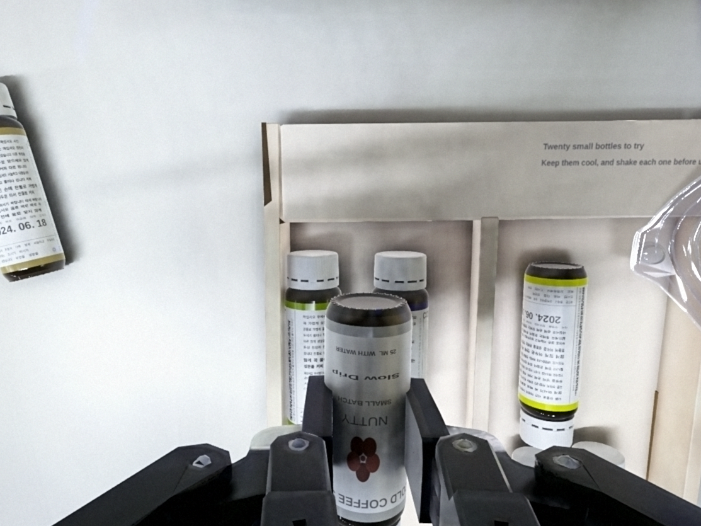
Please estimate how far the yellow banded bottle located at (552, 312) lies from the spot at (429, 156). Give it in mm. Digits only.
80
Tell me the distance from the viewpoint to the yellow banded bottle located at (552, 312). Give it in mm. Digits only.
204
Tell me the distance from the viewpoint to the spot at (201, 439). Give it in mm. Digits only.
233
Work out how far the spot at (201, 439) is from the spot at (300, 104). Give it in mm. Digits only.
160
